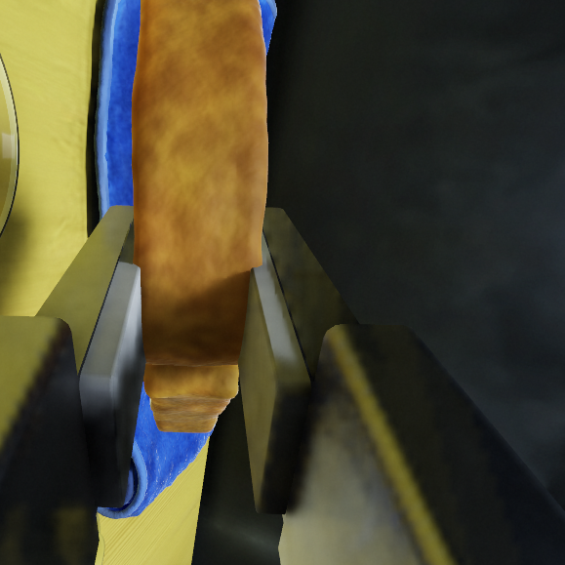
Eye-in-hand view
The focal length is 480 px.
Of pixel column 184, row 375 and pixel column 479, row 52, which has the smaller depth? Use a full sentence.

Looking at pixel column 184, row 375 and pixel column 479, row 52, what sits nearer the lens is pixel column 184, row 375.

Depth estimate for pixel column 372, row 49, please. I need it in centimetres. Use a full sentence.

In camera coordinates, pixel column 372, row 49 has a depth of 51.3 centimeters.

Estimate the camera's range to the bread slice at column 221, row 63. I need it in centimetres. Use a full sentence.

In this image, the depth of the bread slice at column 221, row 63 is roughly 6.7 centimeters.

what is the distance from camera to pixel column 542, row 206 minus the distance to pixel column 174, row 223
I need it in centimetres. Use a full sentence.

From the camera, pixel column 542, row 206 is more distant than pixel column 174, row 223 by 40.1 centimeters.

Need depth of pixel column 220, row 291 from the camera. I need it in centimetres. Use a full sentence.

Seen from the camera, pixel column 220, row 291 lies at a depth of 6.4 centimeters.

